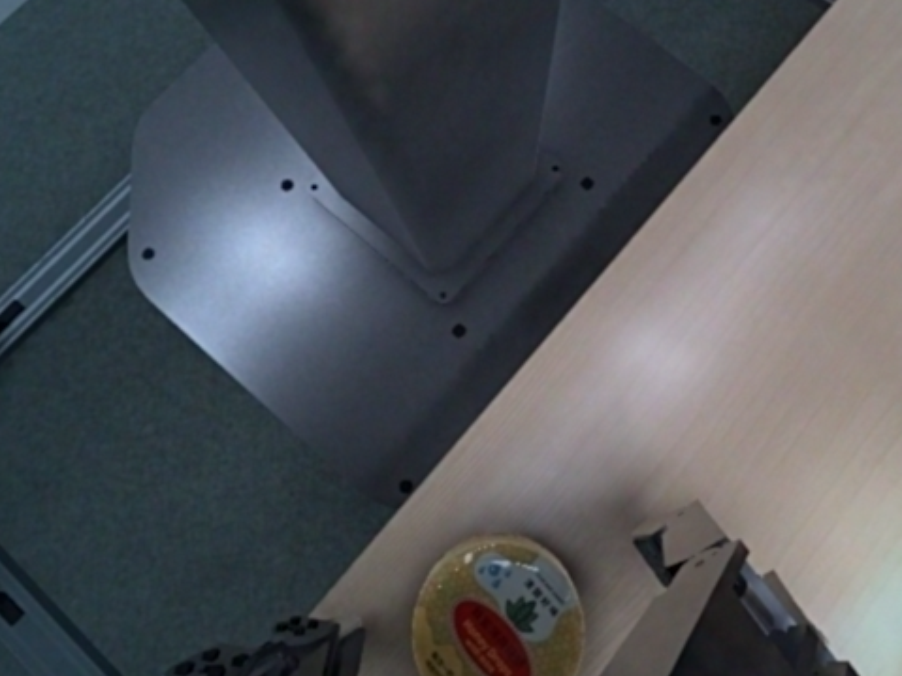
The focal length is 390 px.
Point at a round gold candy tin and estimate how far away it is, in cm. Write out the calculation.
Pixel: (518, 646)
Endpoints: (412, 630), (583, 630)
Size in pixels = 583 - 412 = 171 px
Physical size ~ 7.1 cm
Depth = focal length * physical size / size in pixels = 390 * 7.1 / 171 = 16.2 cm
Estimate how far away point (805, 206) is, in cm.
20.5
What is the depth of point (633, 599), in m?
0.181
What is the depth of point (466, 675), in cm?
15.8
